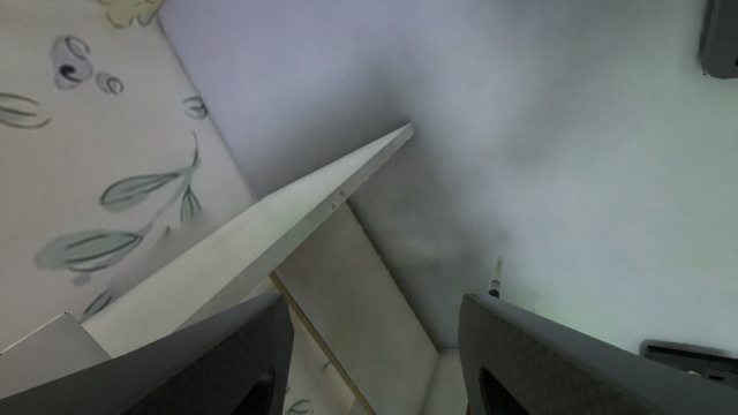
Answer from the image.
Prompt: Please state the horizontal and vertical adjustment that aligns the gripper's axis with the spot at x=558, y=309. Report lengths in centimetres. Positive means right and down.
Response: (21.0, 18.2)

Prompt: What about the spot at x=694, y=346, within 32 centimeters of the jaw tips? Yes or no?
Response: No

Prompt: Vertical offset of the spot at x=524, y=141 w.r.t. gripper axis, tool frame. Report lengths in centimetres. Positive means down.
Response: -0.5

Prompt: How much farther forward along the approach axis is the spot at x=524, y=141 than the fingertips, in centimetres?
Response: 25.1

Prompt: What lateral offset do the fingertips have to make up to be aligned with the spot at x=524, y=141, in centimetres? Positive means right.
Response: 14.0

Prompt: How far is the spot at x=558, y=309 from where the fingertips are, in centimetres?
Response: 38.2

